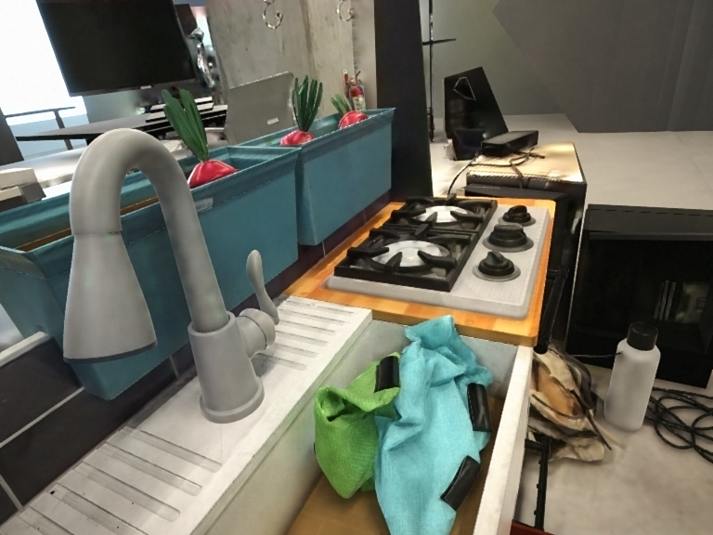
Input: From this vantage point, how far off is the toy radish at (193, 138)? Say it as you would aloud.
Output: Thirty-eight centimetres.
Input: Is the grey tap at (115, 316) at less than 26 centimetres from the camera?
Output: Yep.
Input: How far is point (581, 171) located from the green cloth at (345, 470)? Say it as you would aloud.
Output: One hundred nine centimetres.
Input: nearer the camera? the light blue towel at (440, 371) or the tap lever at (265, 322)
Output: The tap lever.
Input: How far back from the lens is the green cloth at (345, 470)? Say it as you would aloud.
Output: Thirty-two centimetres.
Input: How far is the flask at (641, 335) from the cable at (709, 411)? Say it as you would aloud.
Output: Thirty-two centimetres.
